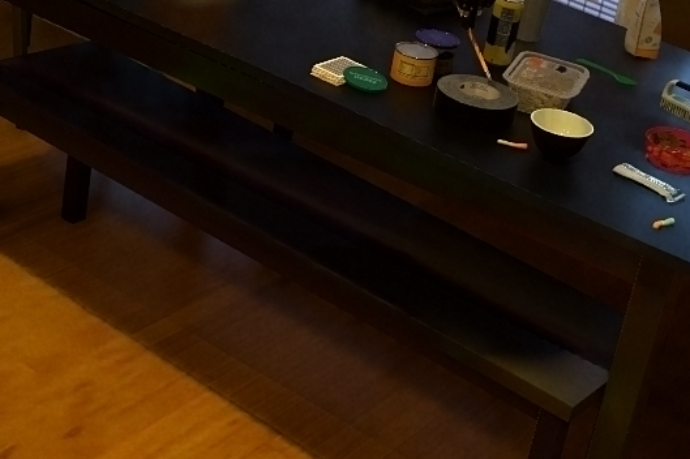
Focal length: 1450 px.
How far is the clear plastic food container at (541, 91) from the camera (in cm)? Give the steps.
Actual span ≈ 14.4 cm
Edges: (503, 74), (576, 95)
Span in pixels = √((576 − 503)² + (95 − 74)²) = 76 px
Distance from the camera = focal length × actual span / span in pixels = 1450 × 14.4 / 76 = 274.7 cm
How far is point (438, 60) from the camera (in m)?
2.843
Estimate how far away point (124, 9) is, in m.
2.878
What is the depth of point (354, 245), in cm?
276.1
